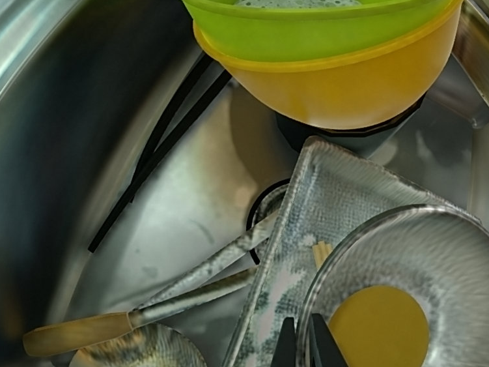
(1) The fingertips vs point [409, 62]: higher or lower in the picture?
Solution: Lower
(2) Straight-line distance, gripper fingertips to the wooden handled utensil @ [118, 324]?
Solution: 17.8 centimeters
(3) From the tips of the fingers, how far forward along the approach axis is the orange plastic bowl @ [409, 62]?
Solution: 12.1 centimeters
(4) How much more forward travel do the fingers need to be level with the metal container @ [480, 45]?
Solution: 19.6 centimeters
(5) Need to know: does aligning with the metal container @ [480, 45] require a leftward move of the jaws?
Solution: No
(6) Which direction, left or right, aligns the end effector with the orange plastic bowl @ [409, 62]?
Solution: Right
